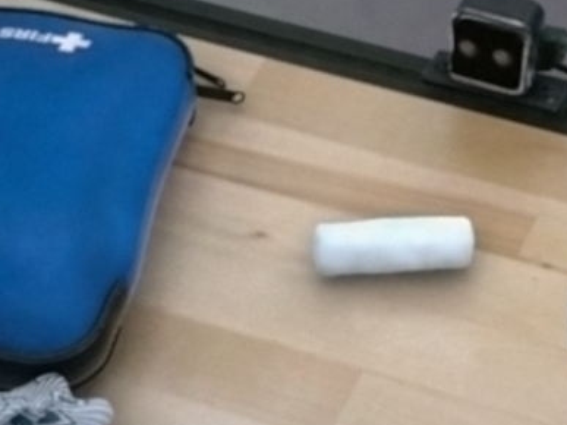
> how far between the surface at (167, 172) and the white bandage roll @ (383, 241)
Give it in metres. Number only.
0.14
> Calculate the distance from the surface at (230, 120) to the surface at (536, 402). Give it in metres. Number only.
0.25
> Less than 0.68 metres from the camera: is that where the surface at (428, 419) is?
no
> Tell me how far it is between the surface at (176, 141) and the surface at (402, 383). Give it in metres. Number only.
0.18
